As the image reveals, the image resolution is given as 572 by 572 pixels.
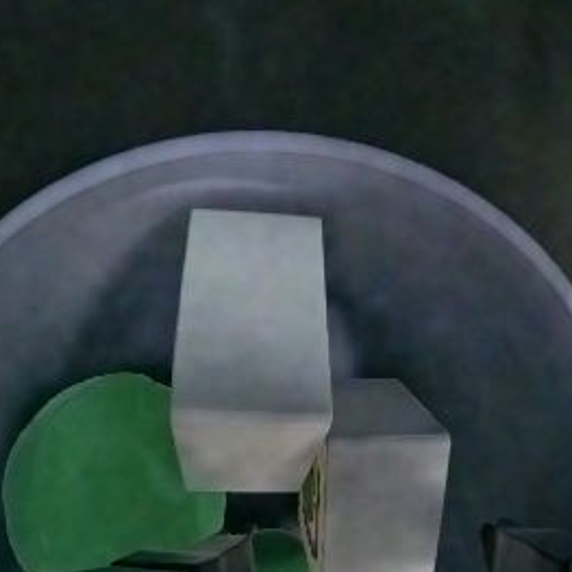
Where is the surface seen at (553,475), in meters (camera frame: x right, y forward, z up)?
(0.051, 0.093, -0.036)

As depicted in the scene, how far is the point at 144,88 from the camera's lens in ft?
0.37

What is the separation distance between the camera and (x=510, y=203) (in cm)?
12.4

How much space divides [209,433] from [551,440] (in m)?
0.06

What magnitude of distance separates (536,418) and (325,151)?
6.8 centimetres

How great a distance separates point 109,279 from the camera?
0.345 feet

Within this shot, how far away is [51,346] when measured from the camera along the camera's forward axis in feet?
0.34

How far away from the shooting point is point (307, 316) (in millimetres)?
79

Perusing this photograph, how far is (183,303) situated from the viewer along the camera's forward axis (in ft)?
0.26

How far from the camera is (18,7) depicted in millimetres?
108

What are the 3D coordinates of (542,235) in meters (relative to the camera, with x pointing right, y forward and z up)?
(0.062, 0.126, 0.013)

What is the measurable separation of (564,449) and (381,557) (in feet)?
0.13

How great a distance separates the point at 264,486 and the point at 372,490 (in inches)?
0.78

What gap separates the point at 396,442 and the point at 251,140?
0.05 metres

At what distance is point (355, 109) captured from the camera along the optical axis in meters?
0.12

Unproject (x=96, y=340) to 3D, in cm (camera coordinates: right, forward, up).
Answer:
(-4.1, 11.4, -1.1)

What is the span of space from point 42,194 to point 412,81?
0.287 ft

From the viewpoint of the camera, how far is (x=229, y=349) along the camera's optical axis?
75 millimetres
